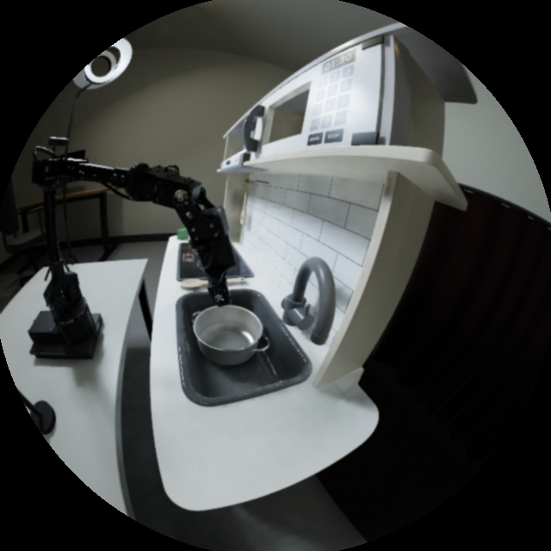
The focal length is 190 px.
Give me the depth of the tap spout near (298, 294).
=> Approx. 312 millimeters
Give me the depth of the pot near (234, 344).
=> Approx. 347 millimeters
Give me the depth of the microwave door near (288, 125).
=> Approx. 213 millimeters
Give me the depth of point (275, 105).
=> Approx. 230 millimeters
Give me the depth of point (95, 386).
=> Approx. 213 millimeters
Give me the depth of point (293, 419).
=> Approx. 178 millimeters
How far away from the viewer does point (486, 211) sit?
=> Approx. 407 millimeters
